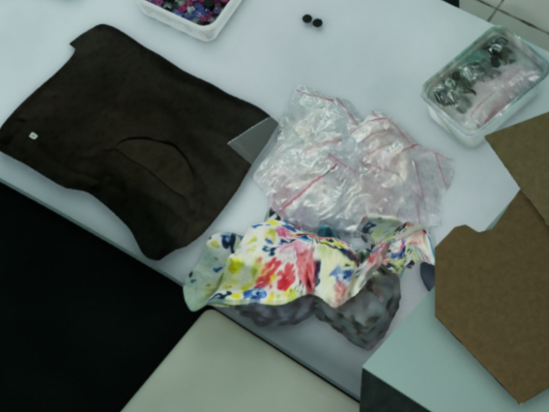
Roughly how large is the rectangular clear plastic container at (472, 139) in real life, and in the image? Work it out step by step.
Physical size: about 19.2 cm
Edges: (439, 123), (530, 46)
Apparent size = sqrt((530 - 439)^2 + (123 - 46)^2) = 119 px
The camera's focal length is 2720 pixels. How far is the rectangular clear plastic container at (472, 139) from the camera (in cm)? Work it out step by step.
Distance from the camera = focal length * physical size / apparent size = 2720 * 19.2 / 119 = 438.9 cm
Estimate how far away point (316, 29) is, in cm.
455.1
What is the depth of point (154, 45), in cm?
457.7
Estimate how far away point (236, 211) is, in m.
4.38
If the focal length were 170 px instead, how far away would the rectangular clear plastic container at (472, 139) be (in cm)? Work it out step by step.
Distance from the camera = focal length * physical size / apparent size = 170 * 19.2 / 119 = 27.4 cm
